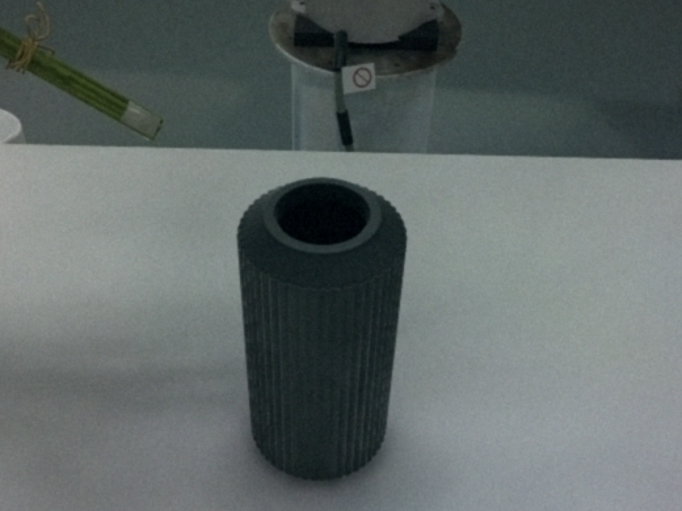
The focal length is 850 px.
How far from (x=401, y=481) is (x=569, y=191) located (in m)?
0.36

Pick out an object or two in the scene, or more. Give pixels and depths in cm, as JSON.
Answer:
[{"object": "dark grey vase", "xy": [314, 406], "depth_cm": 50.9}]

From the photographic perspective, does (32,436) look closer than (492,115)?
Yes

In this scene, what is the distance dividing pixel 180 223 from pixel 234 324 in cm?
13.5

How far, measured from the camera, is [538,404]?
2.046 feet

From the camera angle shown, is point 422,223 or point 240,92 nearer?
point 422,223

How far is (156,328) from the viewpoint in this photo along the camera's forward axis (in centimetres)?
66.7

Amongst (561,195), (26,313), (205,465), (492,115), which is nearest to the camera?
(205,465)

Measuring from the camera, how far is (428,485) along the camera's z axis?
1.872 feet

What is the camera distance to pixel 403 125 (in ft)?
3.50

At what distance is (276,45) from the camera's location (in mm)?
1024

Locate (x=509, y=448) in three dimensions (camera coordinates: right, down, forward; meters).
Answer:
(0.117, 0.135, 0.594)

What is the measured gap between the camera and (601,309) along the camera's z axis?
2.283 ft

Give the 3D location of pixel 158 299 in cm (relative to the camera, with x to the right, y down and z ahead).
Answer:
(-14.9, 3.6, 69.0)

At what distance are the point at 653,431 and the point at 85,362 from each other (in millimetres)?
419

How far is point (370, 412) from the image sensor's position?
53.4 centimetres

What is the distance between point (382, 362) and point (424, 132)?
65.1cm

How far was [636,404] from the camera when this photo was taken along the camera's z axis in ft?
2.06
